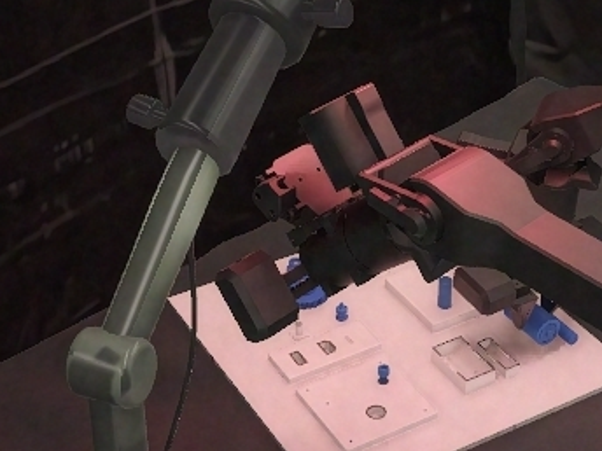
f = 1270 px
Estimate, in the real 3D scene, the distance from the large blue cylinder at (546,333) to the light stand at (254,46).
about 0.84 m
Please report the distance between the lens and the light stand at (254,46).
about 0.61 m
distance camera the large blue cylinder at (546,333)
about 1.37 m
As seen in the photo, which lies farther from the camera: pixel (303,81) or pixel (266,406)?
pixel (303,81)
